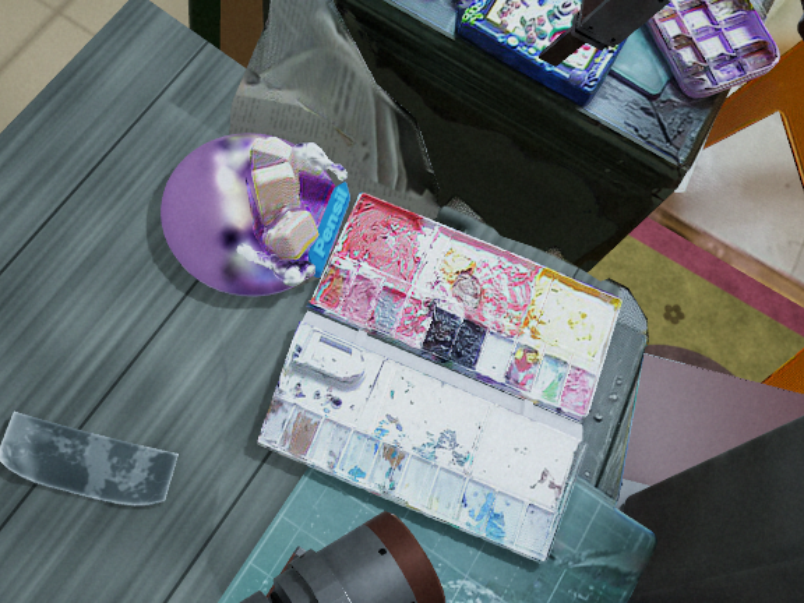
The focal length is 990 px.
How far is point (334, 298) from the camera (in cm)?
97.7
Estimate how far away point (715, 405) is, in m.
1.470
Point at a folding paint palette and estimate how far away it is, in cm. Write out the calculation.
Position in the image: (514, 324)
Edges: (304, 317), (581, 430)
Apparent size = √((581 − 304)² + (430 − 317)²) = 299 px
Real size ≈ 29.2 cm
Distance from the camera = focal length × real size / apparent size = 990 × 29.2 / 299 = 96.7 cm
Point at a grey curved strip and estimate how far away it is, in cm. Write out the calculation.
Position in the image: (32, 458)
Edges: (1, 441), (168, 484)
Apparent size = √((168 − 1)² + (484 − 441)²) = 172 px
Real size ≈ 15.2 cm
Distance from the camera = focal length × real size / apparent size = 990 × 15.2 / 172 = 87.5 cm
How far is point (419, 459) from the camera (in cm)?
92.3
